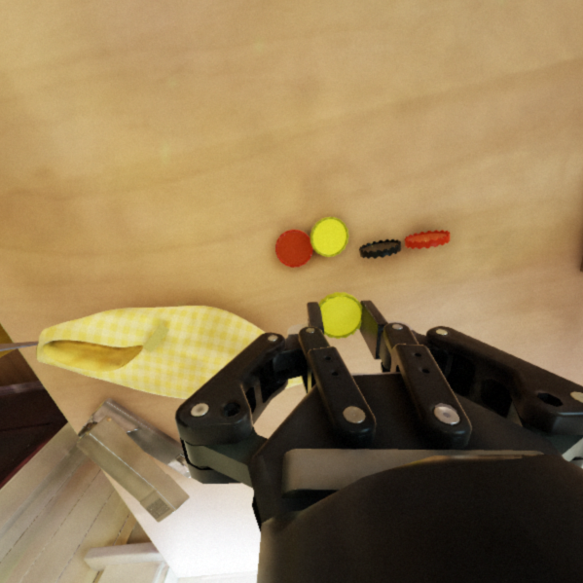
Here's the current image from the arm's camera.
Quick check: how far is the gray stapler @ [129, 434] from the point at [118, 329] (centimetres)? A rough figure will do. 17 cm.
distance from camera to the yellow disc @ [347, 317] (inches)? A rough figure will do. 7 in.
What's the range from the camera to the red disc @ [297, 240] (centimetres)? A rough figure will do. 22 cm.
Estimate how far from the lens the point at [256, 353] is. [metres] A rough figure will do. 0.11 m.
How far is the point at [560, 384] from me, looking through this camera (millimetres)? 84 mm.
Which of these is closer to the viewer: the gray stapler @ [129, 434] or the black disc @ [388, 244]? The black disc.
